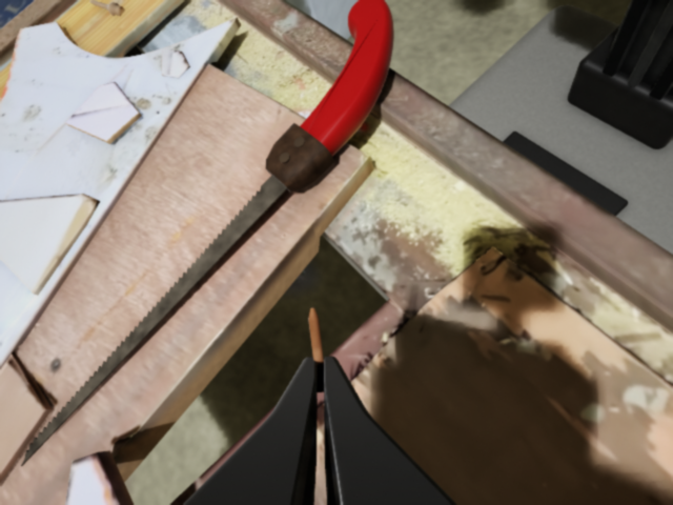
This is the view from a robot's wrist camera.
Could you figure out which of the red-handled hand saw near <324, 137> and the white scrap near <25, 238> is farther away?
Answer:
The white scrap
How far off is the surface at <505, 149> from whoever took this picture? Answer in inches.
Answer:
Roughly 9.4 inches
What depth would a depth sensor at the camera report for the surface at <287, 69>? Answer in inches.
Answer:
Roughly 12.9 inches
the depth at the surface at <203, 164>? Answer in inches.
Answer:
Roughly 11.5 inches
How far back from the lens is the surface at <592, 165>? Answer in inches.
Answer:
Roughly 24.2 inches
